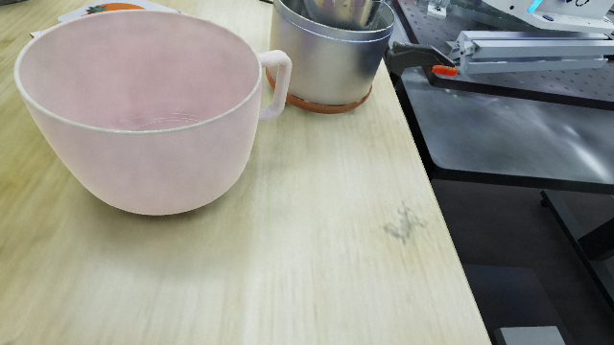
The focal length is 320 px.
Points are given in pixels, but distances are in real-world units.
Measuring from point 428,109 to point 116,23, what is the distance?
34.4cm

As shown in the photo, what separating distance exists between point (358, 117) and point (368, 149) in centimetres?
4.6

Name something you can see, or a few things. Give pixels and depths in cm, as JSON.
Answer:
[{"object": "pink container", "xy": [148, 114], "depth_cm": 26.6}]

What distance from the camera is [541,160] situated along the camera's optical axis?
382mm

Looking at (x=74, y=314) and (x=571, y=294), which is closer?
(x=74, y=314)

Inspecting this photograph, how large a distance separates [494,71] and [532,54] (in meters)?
0.059

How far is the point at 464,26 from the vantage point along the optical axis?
0.572 meters

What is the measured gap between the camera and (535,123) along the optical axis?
433 millimetres

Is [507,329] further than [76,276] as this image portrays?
Yes

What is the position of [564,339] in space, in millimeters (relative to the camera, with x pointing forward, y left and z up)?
(1019, -813, -529)

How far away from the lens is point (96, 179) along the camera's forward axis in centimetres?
17.1

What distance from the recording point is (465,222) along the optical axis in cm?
126.9

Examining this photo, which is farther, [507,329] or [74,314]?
[507,329]

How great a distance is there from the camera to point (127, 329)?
172mm

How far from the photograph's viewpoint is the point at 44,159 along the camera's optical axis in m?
0.232

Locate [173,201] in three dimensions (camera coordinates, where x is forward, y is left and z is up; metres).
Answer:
(0.191, 0.079, -0.017)

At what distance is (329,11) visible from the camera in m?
0.264

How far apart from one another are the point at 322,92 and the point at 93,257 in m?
0.220
